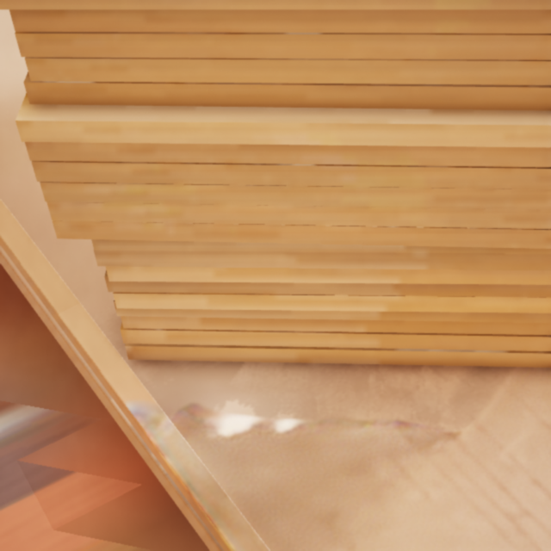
(1) What's the camera depth reading for the stacked board near 228,43, in inches?
Solution: 15.7
(2) Figure out whether the surface at 44,39 or the surface at 485,335 is nearer the camera.
Solution: surface at 44,39
(3) depth of the surface at 71,486
I need it in inches.
Solution: 25.7
